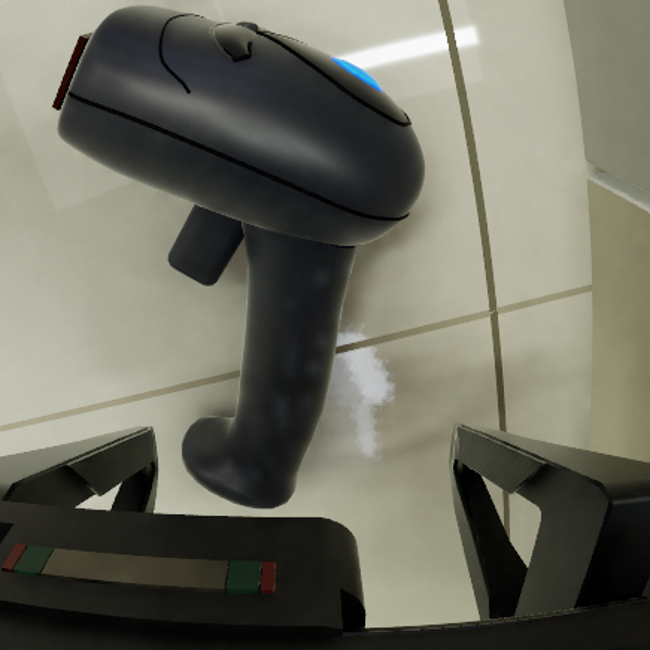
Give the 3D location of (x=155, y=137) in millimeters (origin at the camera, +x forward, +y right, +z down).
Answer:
(123, -38, -43)

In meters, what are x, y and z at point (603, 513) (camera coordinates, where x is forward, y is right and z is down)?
(0.077, 0.042, 0.028)

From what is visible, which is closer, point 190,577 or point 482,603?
point 190,577

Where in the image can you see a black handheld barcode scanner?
(327,131)

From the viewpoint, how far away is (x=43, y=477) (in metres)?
0.085

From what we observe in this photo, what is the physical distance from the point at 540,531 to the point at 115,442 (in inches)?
3.56

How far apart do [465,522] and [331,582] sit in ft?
0.280

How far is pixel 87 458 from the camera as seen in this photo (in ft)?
0.324

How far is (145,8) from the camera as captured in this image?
13.5cm

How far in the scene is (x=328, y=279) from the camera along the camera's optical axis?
16.2cm

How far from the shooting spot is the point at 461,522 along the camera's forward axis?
14.0 centimetres

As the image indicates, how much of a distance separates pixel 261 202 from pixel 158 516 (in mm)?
83

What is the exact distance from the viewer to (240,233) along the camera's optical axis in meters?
0.166

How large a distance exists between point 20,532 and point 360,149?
0.346 feet

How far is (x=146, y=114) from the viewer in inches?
4.72

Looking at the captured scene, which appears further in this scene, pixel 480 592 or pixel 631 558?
pixel 480 592

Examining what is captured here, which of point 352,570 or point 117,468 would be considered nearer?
point 352,570

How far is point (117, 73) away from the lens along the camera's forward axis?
0.117m
